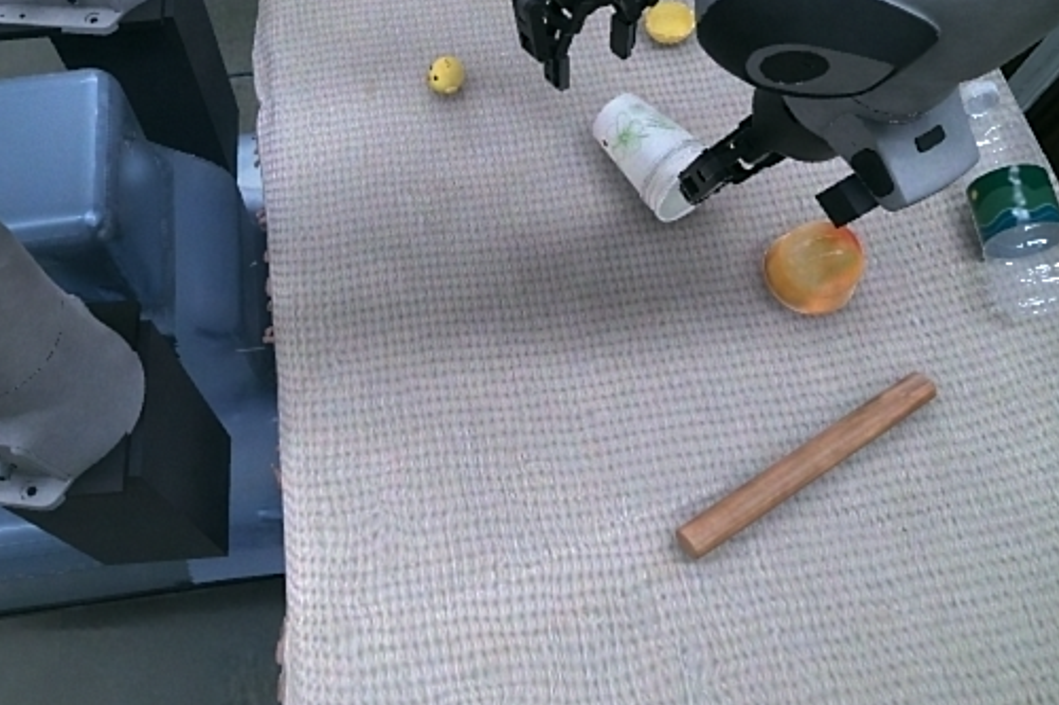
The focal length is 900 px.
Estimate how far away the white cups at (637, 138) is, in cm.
76.8
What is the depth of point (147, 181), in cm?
96.5
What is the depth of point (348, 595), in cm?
67.6
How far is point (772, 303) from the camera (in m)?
0.77
